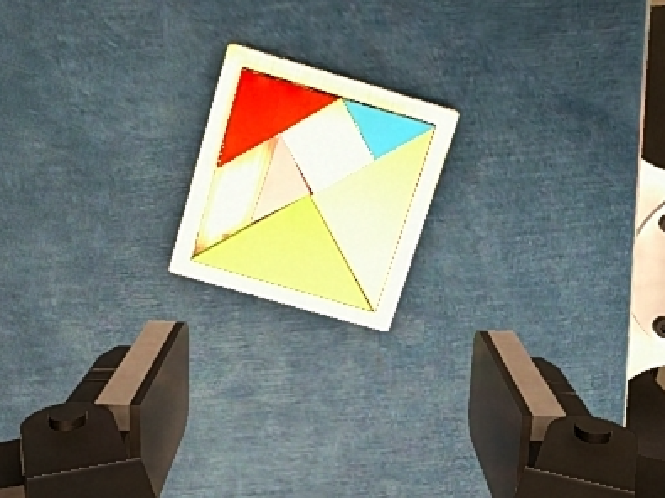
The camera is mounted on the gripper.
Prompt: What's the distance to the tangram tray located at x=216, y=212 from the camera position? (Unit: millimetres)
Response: 404 millimetres

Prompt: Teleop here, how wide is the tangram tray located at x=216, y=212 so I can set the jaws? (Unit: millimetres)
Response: 115 millimetres

